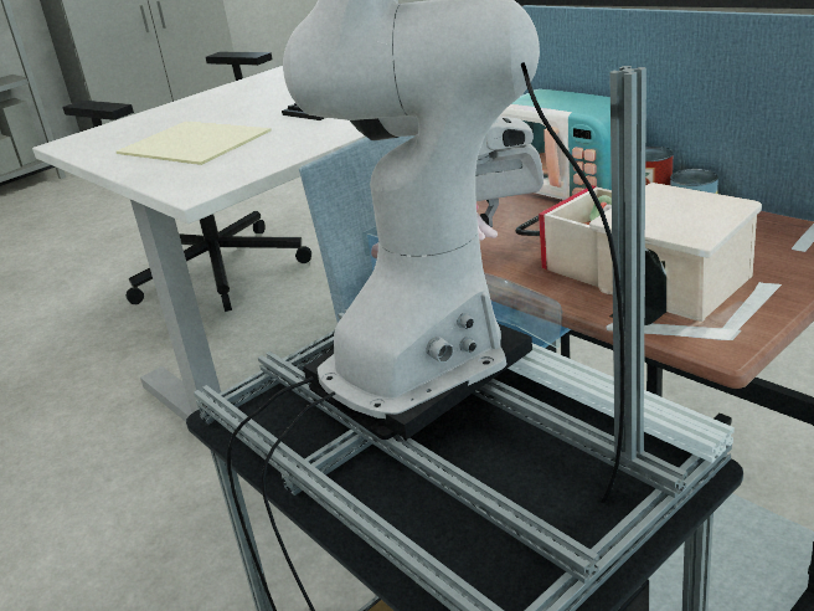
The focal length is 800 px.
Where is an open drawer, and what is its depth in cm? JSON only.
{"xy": [576, 248], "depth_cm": 104.8}
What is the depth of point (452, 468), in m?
0.772
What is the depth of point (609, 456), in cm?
77.2
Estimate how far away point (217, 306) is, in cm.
260.3
